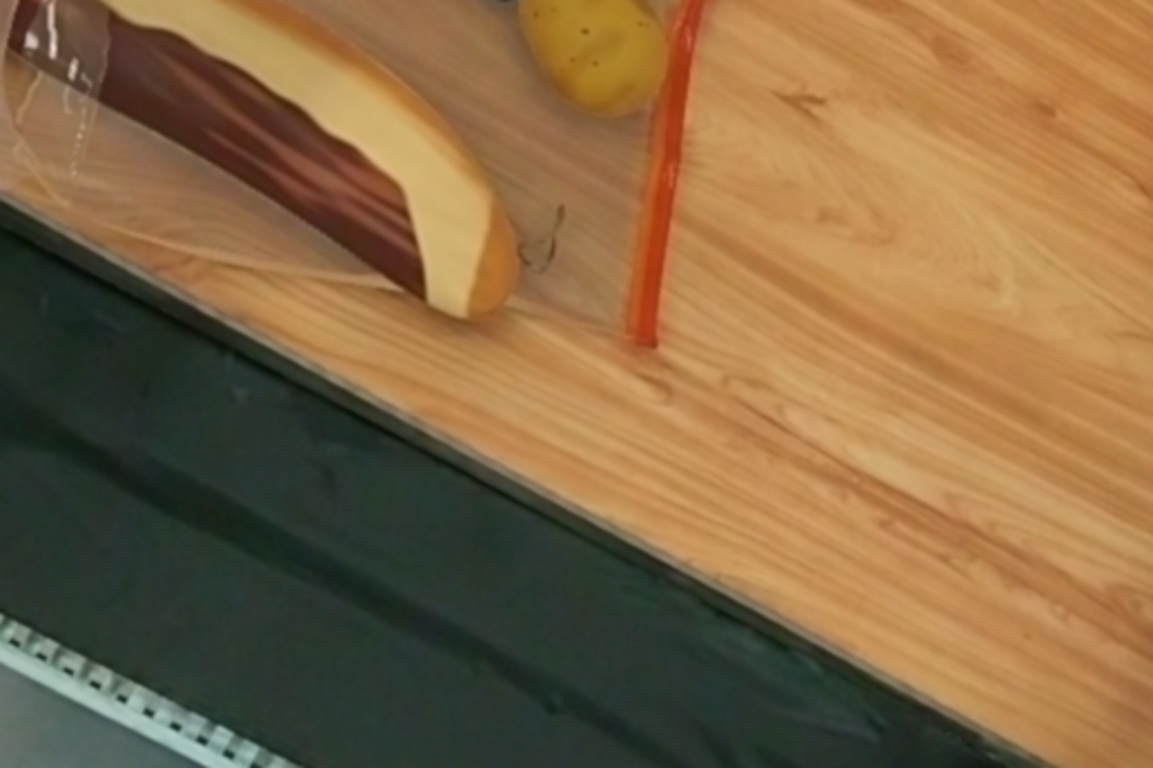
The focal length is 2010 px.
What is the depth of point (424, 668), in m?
0.717
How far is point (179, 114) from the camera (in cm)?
74.3
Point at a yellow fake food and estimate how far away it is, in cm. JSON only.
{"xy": [617, 54], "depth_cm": 78.5}
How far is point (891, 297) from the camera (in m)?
0.828
